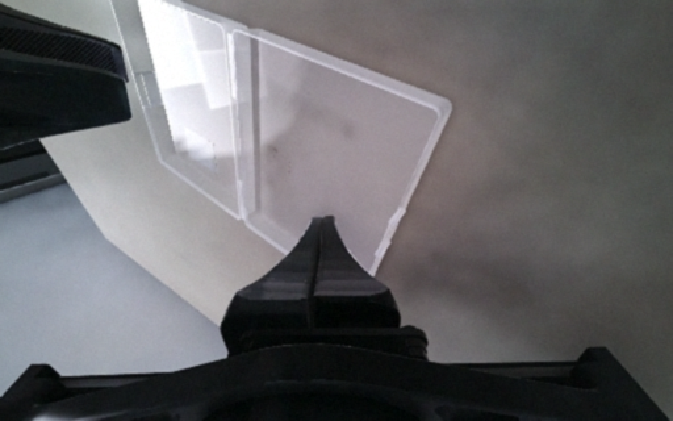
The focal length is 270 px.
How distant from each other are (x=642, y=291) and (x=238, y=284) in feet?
0.91

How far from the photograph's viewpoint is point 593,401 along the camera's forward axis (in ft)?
0.20

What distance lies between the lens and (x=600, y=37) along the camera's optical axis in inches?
2.38

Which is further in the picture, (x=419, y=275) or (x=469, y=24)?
(x=419, y=275)

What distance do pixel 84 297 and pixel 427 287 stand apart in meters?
0.63

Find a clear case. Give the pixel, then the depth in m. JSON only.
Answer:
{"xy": [235, 133], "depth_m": 0.133}

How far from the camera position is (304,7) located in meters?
0.10

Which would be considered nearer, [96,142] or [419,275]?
[419,275]

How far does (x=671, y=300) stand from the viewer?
0.250 feet

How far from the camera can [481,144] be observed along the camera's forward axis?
0.277ft

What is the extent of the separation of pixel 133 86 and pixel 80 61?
0.152 feet

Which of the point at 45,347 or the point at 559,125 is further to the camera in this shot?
the point at 45,347

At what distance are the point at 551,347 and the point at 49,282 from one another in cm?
78.6

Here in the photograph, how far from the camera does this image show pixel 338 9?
9.0 centimetres

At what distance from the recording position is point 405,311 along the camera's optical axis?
144 millimetres

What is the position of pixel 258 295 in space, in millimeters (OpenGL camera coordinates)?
(-22, -24, -75)

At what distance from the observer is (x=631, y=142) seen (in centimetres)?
6.6

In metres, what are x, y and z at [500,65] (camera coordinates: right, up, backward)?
(0.044, 0.039, -0.073)
